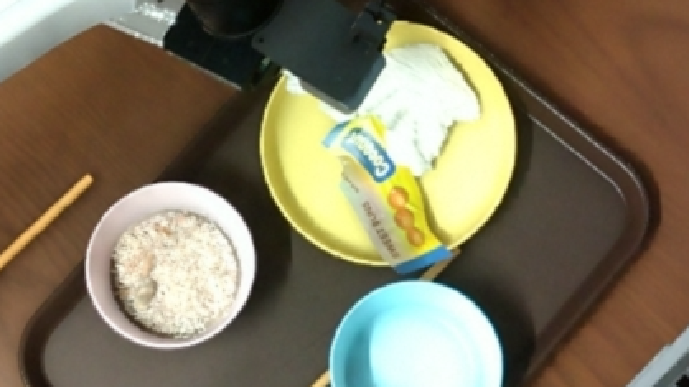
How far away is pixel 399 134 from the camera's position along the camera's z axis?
1.390m

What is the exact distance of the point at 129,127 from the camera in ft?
4.657

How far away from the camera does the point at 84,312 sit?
54.35 inches

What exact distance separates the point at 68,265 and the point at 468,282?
294 mm

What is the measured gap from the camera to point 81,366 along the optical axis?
137.0 centimetres

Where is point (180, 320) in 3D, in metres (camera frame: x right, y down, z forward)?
(-0.118, 0.091, 1.365)

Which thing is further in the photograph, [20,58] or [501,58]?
[501,58]

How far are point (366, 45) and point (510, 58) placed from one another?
0.909 ft

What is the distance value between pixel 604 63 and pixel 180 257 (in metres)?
0.347

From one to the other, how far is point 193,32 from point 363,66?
4.38 inches

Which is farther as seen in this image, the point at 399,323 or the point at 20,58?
the point at 399,323

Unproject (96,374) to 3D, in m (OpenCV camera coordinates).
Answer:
(-0.179, 0.131, 1.368)

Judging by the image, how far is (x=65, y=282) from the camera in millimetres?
1371

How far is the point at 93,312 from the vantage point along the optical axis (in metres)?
1.380

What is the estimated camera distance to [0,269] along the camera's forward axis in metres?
1.396

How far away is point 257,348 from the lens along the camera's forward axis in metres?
1.369

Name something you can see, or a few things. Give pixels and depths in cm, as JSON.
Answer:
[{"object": "blue bowl", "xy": [444, 376], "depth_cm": 135.4}, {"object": "yellow plate", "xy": [454, 209], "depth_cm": 138.5}, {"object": "grey dishwasher rack", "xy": [671, 361], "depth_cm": 125.7}, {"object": "pale pink bowl", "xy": [98, 247], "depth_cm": 135.2}, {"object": "larger white tissue", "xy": [407, 79], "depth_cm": 139.8}]
